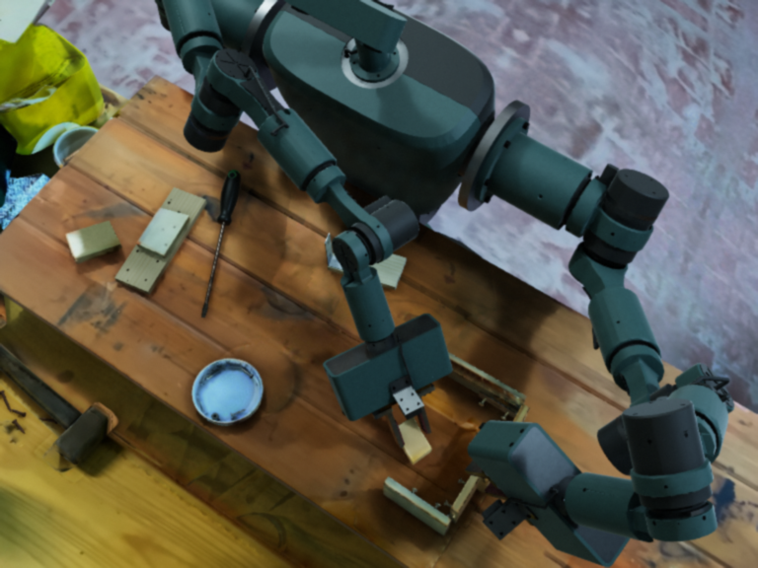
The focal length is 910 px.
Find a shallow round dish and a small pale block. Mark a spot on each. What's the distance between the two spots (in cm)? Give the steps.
Shallow round dish: pixel (242, 390), depth: about 128.7 cm
Small pale block: pixel (415, 447), depth: about 121.1 cm
Offset across the image: about 25.1 cm
Depth offset = 128.7 - 121.1 = 7.6 cm
Distance = sqrt(offset across the image^2 + depth offset^2) = sqrt(25.1^2 + 7.6^2) = 26.2 cm
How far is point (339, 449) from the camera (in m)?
1.25
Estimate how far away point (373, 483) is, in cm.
122.8
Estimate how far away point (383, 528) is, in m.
1.20
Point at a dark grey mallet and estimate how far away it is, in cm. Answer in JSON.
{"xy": [82, 439], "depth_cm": 135.9}
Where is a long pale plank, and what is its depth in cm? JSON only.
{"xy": [148, 274], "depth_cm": 136.3}
